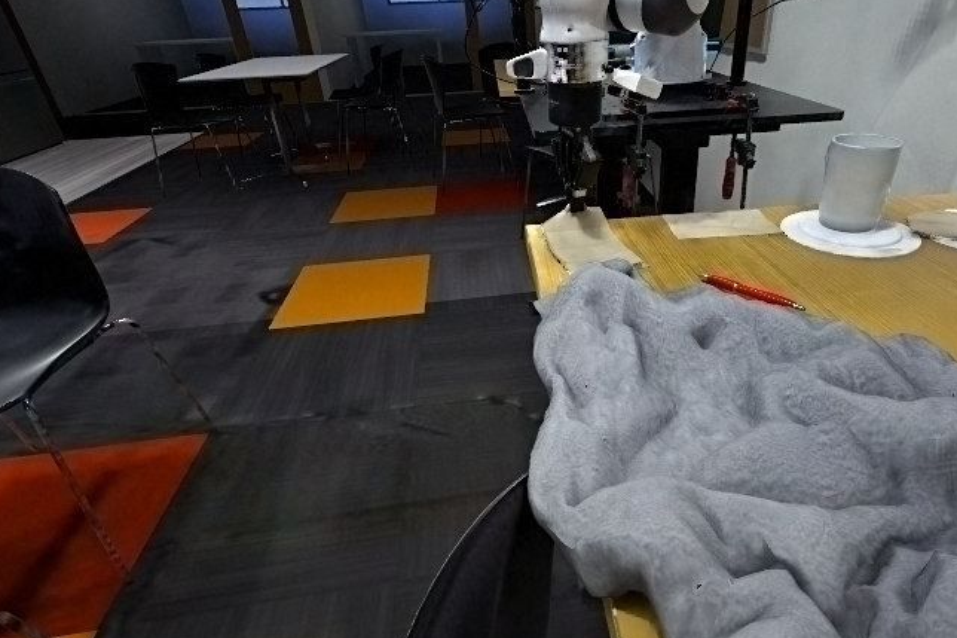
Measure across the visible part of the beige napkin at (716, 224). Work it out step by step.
True size ≈ 16.2 cm
Edge pixels: (668, 227), (771, 221)
Apparent size = √((771 - 668)² + (227 - 221)²) = 103 px
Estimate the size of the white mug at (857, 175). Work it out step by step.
True size ≈ 14.6 cm
Edge pixels: (844, 231), (868, 134)
Apparent size = √((868 - 844)² + (231 - 134)²) = 100 px
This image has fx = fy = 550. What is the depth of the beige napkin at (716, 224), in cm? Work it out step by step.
Depth = focal length × true size / apparent size = 550 × 16.2 / 103 = 86.5 cm
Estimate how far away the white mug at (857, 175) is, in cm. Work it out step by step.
Depth = focal length × true size / apparent size = 550 × 14.6 / 100 = 80.3 cm
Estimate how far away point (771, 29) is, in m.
1.83
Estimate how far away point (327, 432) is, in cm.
163.3
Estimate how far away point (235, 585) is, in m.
1.21
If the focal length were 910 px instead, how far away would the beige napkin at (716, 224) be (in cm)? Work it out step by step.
Depth = focal length × true size / apparent size = 910 × 16.2 / 103 = 143.1 cm
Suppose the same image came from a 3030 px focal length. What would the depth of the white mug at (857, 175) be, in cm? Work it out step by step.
Depth = focal length × true size / apparent size = 3030 × 14.6 / 100 = 442.4 cm
